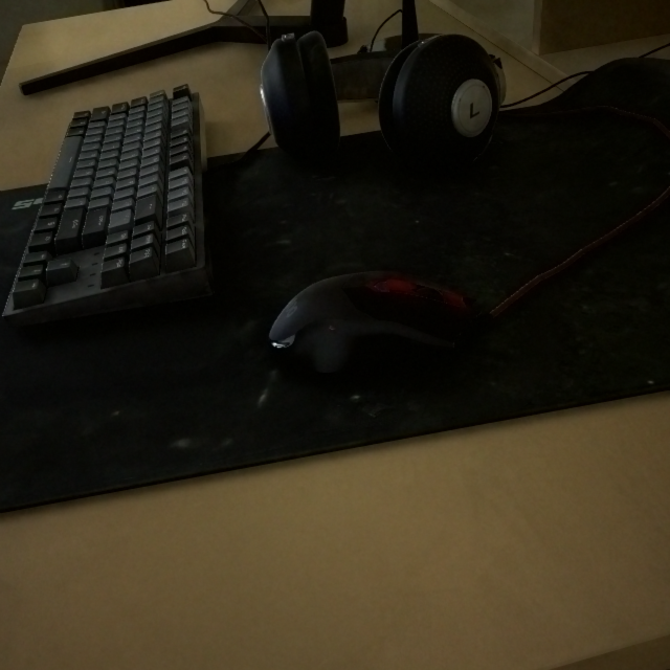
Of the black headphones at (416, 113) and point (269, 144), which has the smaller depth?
The black headphones at (416, 113)
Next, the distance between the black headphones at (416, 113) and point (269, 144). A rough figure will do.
Approx. 0.19 meters
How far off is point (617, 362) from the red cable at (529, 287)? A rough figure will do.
Approx. 0.07 meters
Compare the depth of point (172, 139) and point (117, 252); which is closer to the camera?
Point (117, 252)
